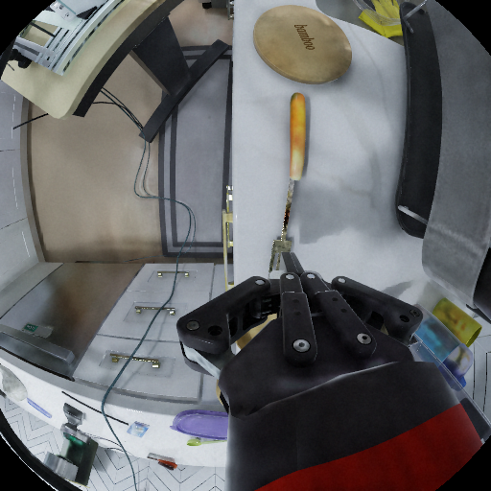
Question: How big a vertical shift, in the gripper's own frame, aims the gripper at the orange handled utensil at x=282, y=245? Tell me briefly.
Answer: 3 mm up in the wrist view.

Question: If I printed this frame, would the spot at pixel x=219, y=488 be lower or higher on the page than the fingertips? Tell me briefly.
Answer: In the frame, the spot at pixel x=219, y=488 appears lower than the fingertips.

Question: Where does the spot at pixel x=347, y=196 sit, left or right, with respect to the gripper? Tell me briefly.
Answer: I'd say right.

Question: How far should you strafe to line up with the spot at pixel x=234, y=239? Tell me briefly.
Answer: Approximately 43 mm left.

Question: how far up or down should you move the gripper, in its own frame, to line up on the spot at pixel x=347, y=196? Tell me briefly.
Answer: It's 50 mm up.

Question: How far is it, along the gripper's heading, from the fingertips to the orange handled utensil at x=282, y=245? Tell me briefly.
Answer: Approximately 32 mm.

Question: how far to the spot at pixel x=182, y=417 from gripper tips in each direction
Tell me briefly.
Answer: You'd move 157 mm left, 360 mm down and 17 mm forward.

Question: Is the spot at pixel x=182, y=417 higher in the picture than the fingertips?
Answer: No.

